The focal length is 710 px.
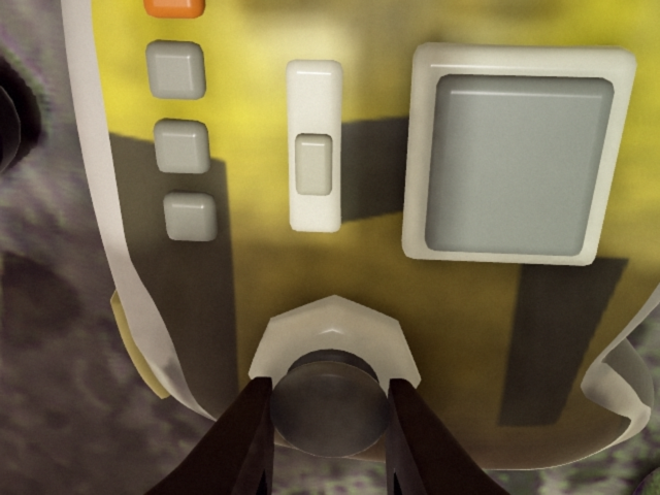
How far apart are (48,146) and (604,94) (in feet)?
0.349

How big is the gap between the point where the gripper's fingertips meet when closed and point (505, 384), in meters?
0.029

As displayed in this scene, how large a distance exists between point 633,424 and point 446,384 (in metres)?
0.044

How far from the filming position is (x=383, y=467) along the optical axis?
18.6 cm

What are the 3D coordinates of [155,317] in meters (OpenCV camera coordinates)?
(-0.029, 0.012, 0.117)

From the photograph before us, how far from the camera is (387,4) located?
90mm

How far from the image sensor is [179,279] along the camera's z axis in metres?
0.113

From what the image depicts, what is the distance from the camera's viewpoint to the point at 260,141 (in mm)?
100

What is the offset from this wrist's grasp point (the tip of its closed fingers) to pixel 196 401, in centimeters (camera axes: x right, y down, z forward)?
(-2.4, 0.1, 0.7)

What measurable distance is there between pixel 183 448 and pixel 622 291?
119 millimetres

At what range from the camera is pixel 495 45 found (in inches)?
3.54

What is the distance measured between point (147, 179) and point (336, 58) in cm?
3.4

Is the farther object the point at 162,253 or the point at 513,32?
the point at 162,253

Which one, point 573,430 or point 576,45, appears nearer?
point 576,45

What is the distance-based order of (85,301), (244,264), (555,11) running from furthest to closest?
(85,301), (244,264), (555,11)

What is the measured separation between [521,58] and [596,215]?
2.5cm

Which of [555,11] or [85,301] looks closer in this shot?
[555,11]

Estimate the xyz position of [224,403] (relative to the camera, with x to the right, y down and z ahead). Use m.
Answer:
(-0.018, 0.027, 0.122)

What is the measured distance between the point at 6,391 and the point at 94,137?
9.7 centimetres

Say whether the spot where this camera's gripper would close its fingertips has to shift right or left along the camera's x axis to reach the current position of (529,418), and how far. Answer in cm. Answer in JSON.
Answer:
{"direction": "right", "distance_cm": 3.4}

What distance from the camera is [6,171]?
145 mm

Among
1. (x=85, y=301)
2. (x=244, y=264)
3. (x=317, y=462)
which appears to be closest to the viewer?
(x=244, y=264)

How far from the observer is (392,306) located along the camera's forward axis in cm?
11.3

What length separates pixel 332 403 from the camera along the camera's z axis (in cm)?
10.6

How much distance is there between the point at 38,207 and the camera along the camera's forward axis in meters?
0.149

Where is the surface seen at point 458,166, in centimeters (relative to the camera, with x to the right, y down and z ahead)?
(1.7, -1.1, 9.3)

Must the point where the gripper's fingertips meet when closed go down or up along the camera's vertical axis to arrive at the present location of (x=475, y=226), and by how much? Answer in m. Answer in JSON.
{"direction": "up", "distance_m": 0.029}
